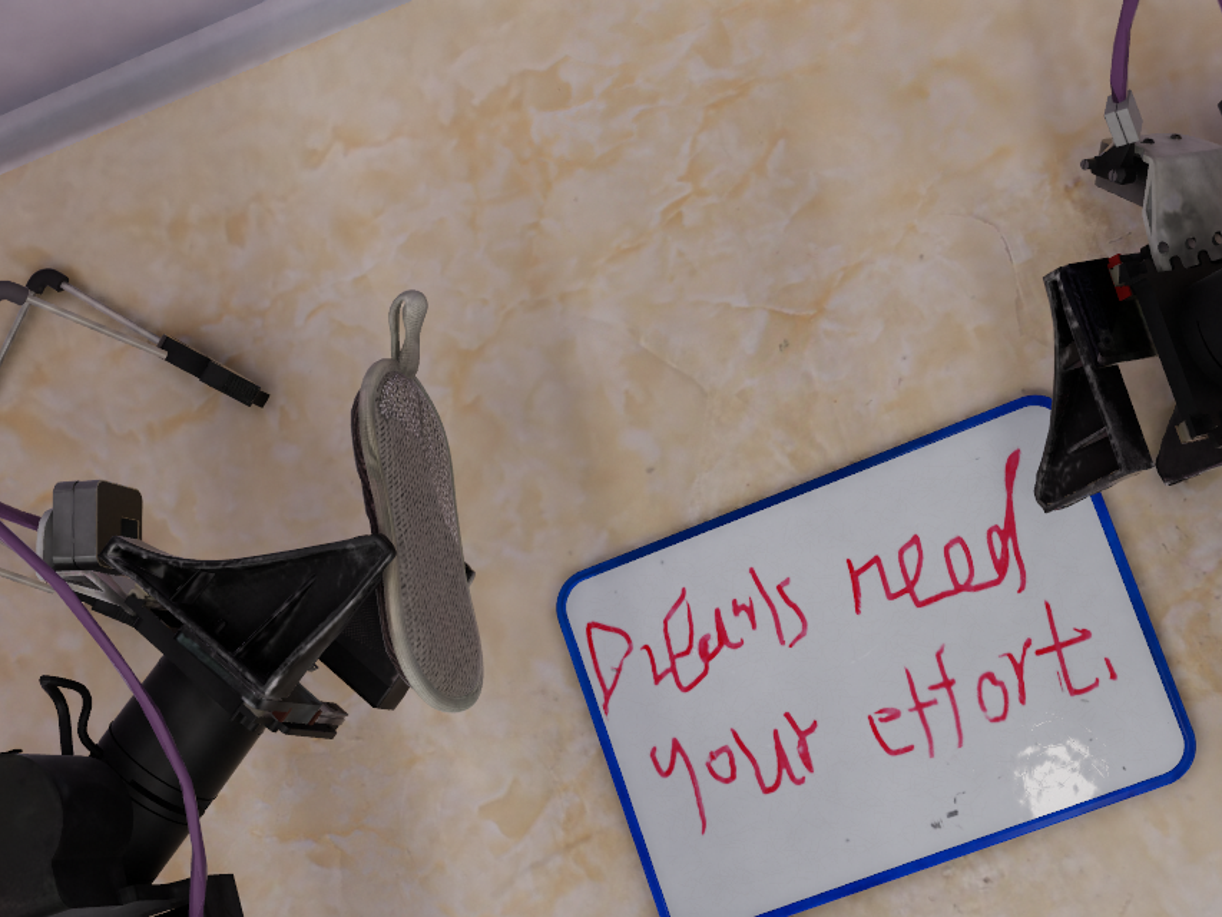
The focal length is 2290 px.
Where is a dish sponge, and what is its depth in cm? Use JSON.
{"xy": [383, 459], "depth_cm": 97.9}
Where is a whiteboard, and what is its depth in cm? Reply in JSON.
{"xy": [830, 641], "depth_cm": 122.5}
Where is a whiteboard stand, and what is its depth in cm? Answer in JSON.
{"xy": [181, 350], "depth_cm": 130.9}
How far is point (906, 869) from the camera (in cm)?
120.5
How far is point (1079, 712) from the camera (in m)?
1.19
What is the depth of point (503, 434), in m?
1.29
